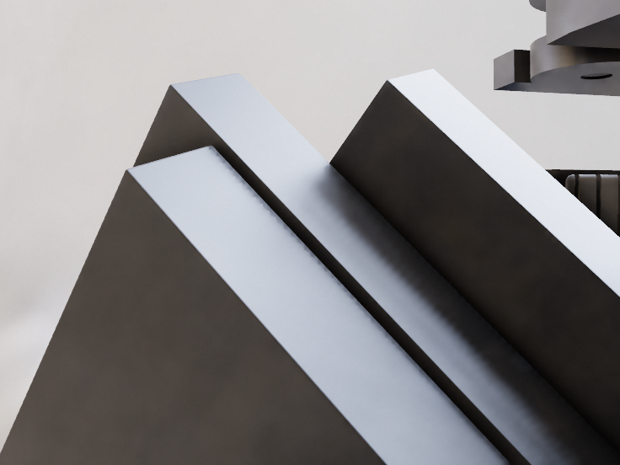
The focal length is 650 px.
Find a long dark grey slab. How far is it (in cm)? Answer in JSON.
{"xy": [569, 274], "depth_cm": 9.4}
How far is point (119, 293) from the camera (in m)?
0.098
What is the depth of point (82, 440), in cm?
11.6
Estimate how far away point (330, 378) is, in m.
0.082
